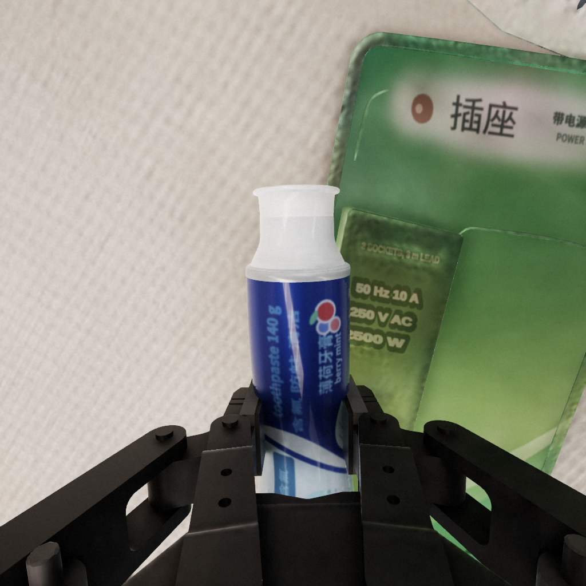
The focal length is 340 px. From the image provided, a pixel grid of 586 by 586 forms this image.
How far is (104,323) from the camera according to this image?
0.242m

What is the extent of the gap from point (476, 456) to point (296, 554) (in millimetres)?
52

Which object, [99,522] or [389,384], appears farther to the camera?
[389,384]

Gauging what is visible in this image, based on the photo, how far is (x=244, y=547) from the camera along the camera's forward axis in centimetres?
5.3

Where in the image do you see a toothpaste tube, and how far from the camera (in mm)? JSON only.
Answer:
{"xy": [297, 367], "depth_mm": 112}

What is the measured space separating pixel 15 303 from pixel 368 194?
0.255 metres

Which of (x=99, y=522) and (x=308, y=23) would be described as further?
(x=308, y=23)

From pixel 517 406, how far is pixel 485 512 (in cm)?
17.0

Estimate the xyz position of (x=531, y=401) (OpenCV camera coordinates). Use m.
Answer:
(0.160, 0.073, 0.230)

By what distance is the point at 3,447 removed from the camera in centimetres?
26.9

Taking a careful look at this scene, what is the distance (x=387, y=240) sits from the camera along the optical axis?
177 mm

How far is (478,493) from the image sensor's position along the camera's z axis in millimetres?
246

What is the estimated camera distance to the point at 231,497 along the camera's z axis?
0.067m

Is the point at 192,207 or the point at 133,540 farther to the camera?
the point at 192,207

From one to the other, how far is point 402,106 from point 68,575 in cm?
23.5

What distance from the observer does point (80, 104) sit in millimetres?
214

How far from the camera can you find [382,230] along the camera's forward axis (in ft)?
0.579

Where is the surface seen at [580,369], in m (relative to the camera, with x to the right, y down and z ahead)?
(0.187, 0.050, 0.223)
